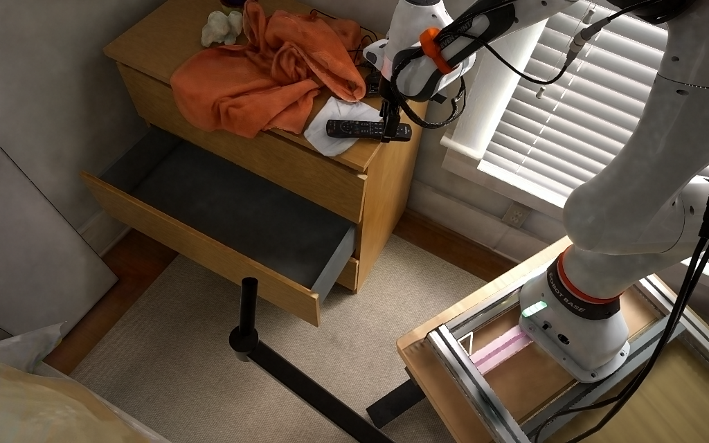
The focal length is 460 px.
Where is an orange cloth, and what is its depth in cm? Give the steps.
Pixel: (284, 41)
Edges: (188, 59), (365, 86)
Apparent size = sqrt((365 - 188)^2 + (86 - 59)^2) = 179 px
Physical size ≈ 48.2 cm
Depth = focal length * physical size / apparent size = 460 * 48.2 / 179 = 123.9 cm
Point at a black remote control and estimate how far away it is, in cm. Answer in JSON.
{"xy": [343, 127], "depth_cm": 114.5}
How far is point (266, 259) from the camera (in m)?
1.451
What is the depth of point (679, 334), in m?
0.965
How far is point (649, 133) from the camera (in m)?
0.591
